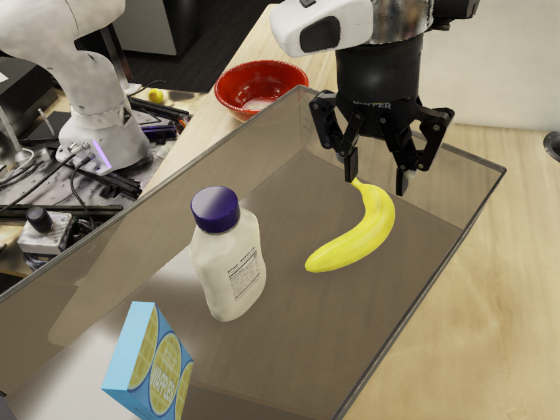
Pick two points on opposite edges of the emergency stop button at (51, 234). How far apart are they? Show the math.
Physical span ≈ 9.0 cm
Edge pixels: (45, 257), (57, 212)
Span in pixels = √((57 - 45)² + (257 - 212)²) = 47 px
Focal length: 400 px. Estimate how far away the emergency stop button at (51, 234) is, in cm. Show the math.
Depth = focal length · physical span / span in pixels = 400 · 9.0 / 47 = 76.6 cm
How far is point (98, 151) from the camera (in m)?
0.893
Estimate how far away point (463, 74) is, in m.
0.590
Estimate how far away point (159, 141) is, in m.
1.028
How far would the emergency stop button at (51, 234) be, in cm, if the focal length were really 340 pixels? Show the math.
Depth = focal length · physical span / span in pixels = 340 · 9.0 / 47 = 65.1 cm
